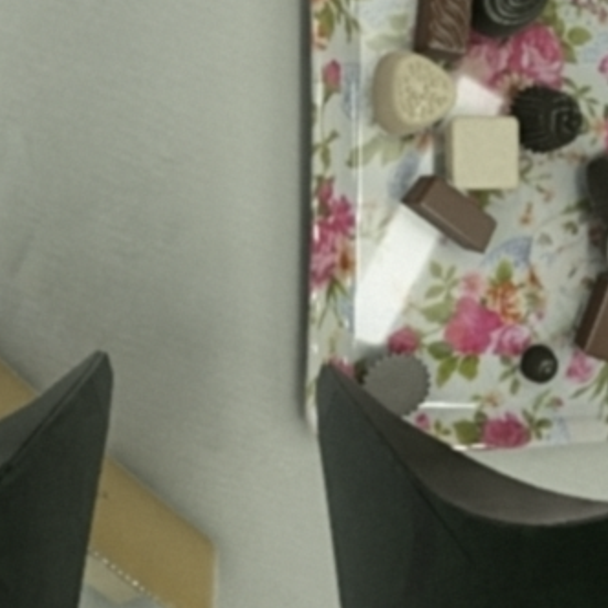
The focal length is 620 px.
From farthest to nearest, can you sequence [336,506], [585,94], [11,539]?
1. [585,94]
2. [336,506]
3. [11,539]

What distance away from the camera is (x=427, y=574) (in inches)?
2.86

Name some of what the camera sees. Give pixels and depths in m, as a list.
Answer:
- square cream chocolate (482, 152): 0.223 m
- brown bar chocolate (442, 19): 0.210 m

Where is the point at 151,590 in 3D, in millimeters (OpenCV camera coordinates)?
(-54, 106, 207)

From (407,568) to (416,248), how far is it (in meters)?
0.178

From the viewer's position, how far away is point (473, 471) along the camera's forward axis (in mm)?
82

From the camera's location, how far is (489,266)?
9.89 inches

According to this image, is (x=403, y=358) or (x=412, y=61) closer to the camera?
(x=412, y=61)

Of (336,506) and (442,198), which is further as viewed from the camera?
(442,198)

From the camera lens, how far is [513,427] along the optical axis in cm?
26.4

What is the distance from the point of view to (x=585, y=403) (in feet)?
0.896

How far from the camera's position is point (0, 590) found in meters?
0.070

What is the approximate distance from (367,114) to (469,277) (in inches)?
3.07

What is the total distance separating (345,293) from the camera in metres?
0.246

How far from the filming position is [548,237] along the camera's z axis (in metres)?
0.251

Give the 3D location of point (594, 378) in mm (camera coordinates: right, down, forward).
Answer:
(138, 34, 272)

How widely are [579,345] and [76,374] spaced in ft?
0.715

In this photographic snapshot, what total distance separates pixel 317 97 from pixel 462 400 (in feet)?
0.464
